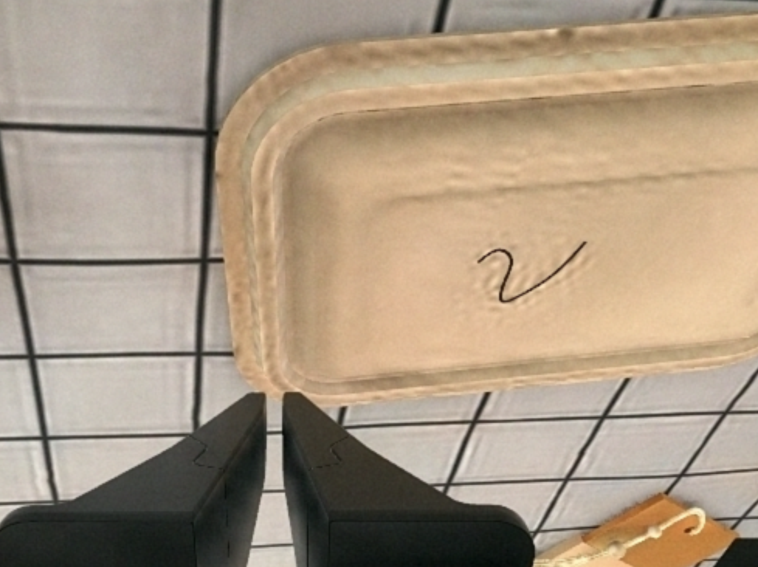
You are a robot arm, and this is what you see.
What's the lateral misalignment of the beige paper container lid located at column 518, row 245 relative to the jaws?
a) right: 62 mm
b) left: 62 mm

a

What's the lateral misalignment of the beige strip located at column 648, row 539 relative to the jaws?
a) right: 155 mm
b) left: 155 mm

a

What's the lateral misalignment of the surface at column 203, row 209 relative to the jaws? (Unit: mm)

left: 18 mm

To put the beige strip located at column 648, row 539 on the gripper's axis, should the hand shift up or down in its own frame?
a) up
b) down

b

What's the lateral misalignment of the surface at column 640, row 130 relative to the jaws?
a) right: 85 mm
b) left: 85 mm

a

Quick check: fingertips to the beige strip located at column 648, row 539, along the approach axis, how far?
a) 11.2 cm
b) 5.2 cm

a

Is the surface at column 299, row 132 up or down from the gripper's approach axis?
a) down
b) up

b

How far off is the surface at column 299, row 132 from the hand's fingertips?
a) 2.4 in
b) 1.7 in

a

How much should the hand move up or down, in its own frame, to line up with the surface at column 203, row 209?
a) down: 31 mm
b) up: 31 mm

b

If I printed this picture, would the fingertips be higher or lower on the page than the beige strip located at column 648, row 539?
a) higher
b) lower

a

